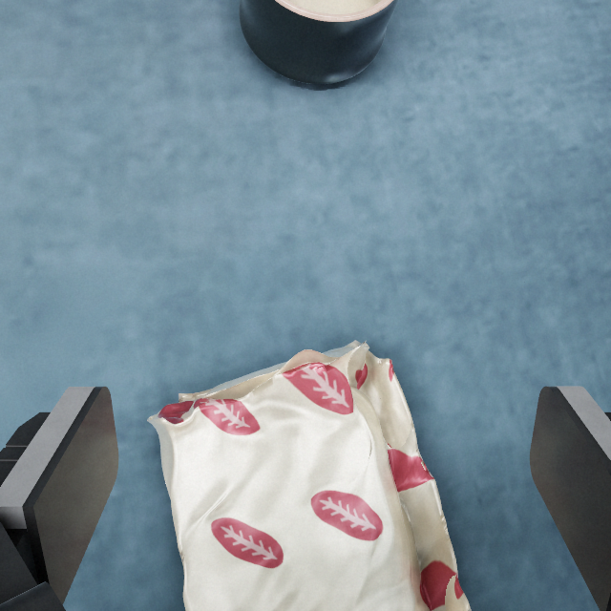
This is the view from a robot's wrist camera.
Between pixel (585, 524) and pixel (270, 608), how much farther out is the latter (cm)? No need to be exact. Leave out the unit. 7
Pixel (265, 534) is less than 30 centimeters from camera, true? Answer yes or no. Yes.
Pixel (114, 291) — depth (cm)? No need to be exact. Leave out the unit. 22
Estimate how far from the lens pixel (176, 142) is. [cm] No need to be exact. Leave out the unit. 23
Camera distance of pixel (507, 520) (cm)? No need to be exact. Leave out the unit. 22
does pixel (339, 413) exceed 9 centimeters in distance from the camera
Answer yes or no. Yes.
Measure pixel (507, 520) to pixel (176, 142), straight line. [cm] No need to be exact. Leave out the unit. 18
